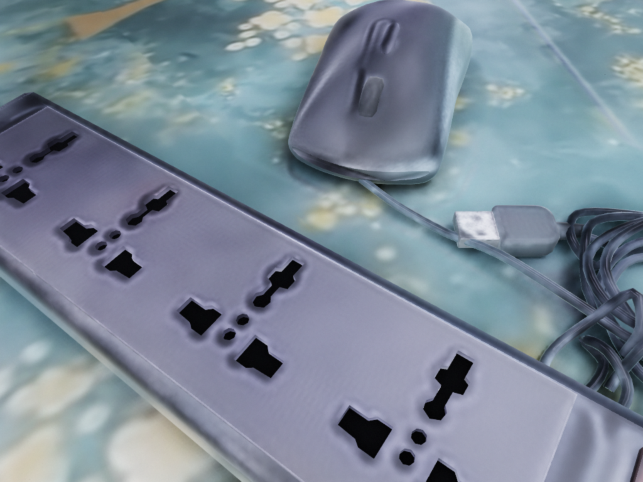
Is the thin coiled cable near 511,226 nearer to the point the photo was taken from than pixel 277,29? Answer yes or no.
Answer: Yes.
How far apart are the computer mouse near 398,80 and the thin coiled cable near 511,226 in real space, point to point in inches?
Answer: About 2.5 in.
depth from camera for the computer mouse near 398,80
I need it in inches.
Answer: About 6.8 in.
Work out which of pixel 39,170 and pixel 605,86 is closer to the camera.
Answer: Pixel 39,170.
